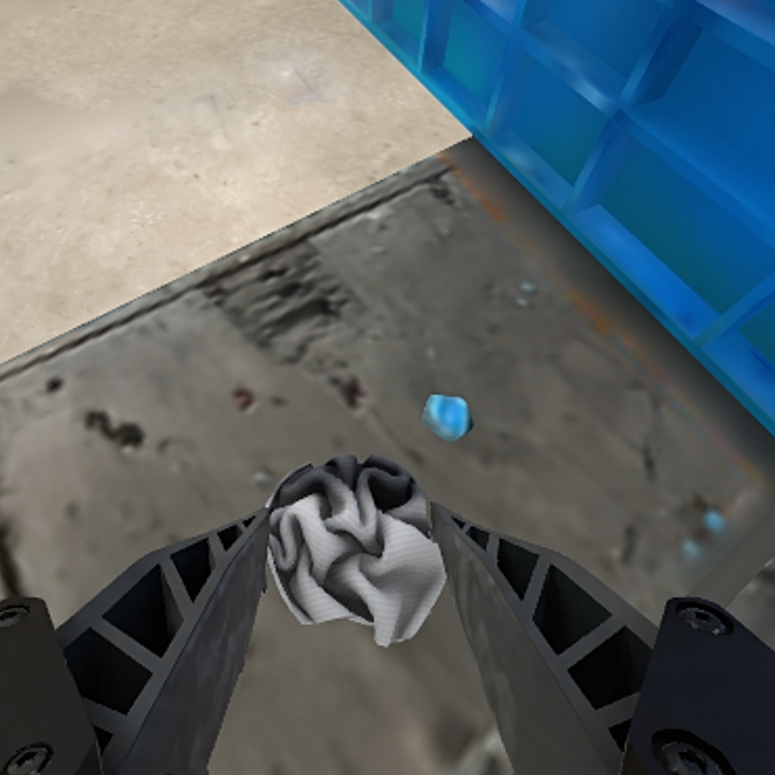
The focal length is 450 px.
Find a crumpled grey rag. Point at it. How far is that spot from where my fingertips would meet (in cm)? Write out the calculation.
Where the fingertips would meet: pixel (353, 535), depth ≈ 12.2 cm
Crumpled grey rag: pixel (372, 577), depth ≈ 10.9 cm
Ahead = object depth - fingertip depth = 10.9 - 12.2 = -1.3 cm
Right of the fingertips ≈ 0.5 cm
Down from the fingertips ≈ 0.7 cm
Distance = √(ahead² + right² + down²) = √((-1.3)² + 0.5² + 0.7²) = 1.6 cm
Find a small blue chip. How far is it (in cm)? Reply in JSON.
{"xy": [458, 420], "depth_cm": 15.6}
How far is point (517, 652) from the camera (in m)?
0.065
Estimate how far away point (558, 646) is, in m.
0.078
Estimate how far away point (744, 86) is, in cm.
12.0
